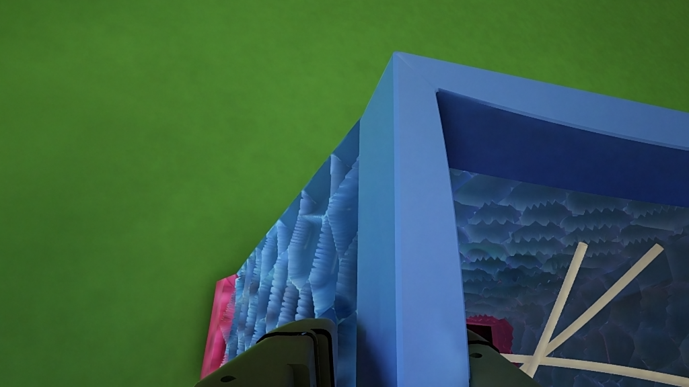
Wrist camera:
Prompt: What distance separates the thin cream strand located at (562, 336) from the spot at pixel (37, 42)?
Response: Just about 237 mm.

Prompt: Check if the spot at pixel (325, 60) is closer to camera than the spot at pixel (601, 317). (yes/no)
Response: no

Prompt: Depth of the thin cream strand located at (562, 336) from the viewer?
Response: I'd say 152 mm.

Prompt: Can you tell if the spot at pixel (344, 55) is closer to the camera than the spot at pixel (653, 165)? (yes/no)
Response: no

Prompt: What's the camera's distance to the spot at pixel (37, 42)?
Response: Somewhere near 238 mm.

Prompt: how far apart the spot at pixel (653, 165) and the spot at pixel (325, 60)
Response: My estimate is 220 mm.

